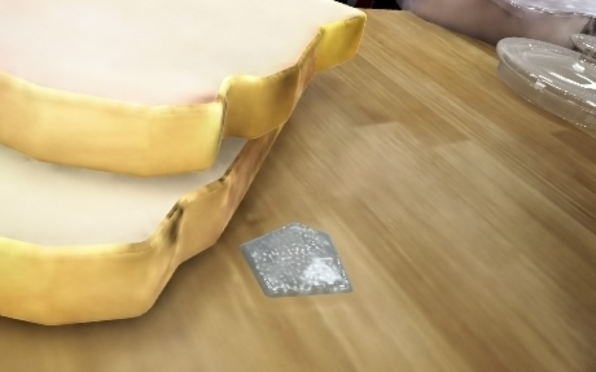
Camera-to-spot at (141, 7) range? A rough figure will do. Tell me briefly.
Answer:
13 cm or so.
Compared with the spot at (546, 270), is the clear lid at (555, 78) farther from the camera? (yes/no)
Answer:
Yes.
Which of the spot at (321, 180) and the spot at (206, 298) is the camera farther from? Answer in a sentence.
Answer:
The spot at (321, 180) is the farther one.
